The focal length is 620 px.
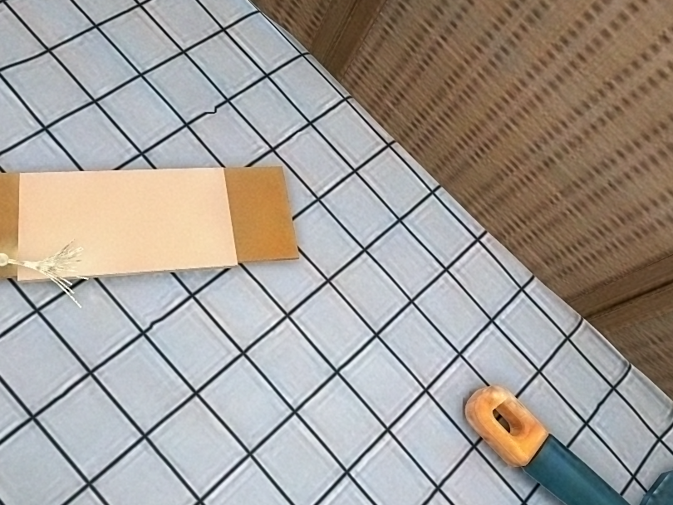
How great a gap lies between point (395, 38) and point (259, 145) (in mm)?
424

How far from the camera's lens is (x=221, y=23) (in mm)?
464

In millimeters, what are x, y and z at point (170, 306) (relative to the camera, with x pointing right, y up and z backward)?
(-102, -33, -372)

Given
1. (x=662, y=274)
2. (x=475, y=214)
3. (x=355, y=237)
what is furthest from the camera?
(x=475, y=214)

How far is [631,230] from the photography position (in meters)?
0.735

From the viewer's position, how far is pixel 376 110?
0.887 metres

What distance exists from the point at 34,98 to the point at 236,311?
0.189m

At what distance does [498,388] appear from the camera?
401mm

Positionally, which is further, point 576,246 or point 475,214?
point 475,214

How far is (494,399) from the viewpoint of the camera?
39.7 cm

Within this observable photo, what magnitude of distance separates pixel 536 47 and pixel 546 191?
0.176 meters

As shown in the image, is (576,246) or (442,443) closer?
(442,443)

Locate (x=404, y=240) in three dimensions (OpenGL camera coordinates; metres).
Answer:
(0.047, 0.008, -0.447)

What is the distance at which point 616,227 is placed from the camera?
746 mm

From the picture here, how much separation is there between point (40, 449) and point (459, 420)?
256mm

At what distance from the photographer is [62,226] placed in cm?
36.2

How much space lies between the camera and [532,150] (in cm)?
76.0
